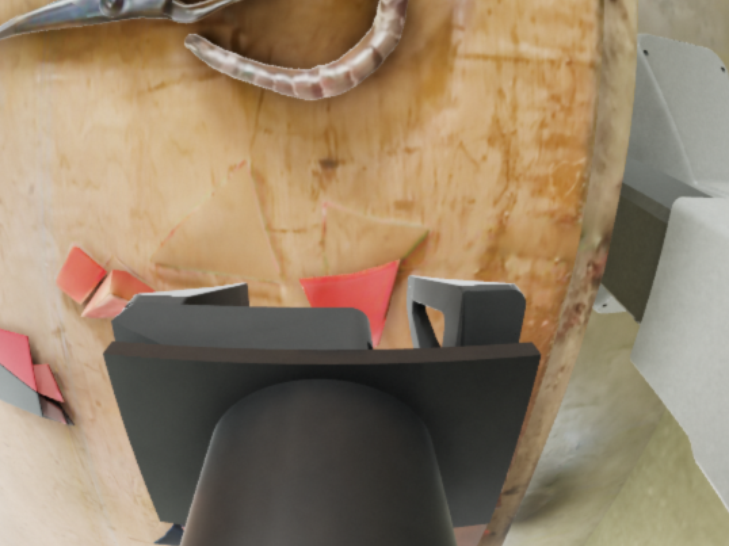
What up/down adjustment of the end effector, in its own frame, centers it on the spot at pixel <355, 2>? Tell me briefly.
Move the gripper 130mm up.
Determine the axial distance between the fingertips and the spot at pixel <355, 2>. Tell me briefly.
38mm along the approach axis.
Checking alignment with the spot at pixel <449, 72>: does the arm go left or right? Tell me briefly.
I'd say right.
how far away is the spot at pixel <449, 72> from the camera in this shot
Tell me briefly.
I'd say 211mm.
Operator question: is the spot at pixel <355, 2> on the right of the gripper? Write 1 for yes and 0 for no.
1
